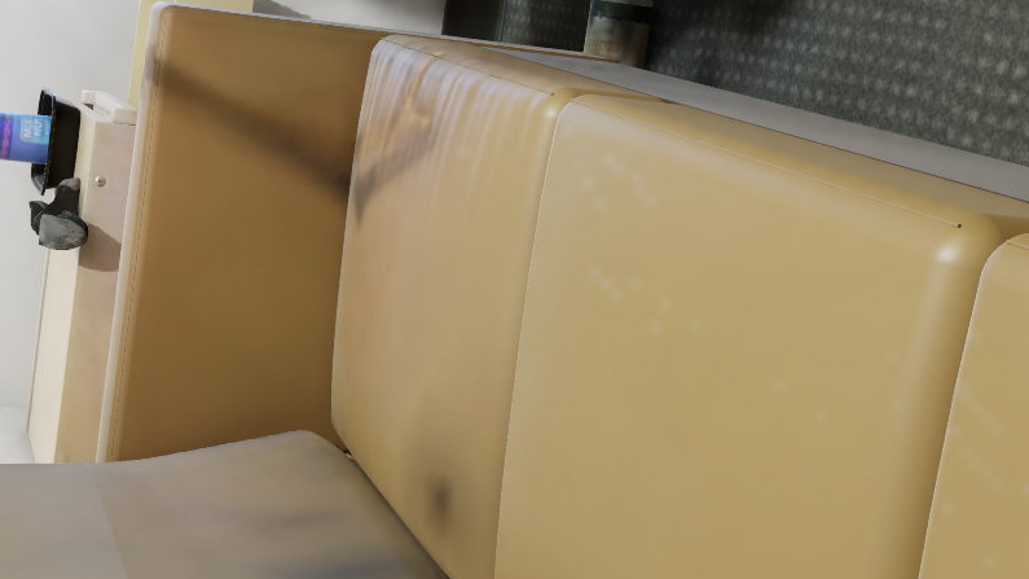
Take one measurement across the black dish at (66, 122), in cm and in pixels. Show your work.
True size ~ 13.3 cm
Opposite edges: (50, 188), (61, 98)
Size in pixels = sqrt((61 - 50)**2 + (188 - 98)**2) = 91 px
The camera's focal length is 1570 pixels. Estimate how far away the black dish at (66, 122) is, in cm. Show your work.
Distance from the camera = focal length * true size / size in pixels = 1570 * 13.3 / 91 = 229.5 cm
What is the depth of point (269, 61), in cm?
194.6
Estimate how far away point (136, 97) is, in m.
2.467
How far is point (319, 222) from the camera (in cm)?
200.0
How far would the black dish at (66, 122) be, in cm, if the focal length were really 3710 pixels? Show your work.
Distance from the camera = focal length * true size / size in pixels = 3710 * 13.3 / 91 = 542.2 cm
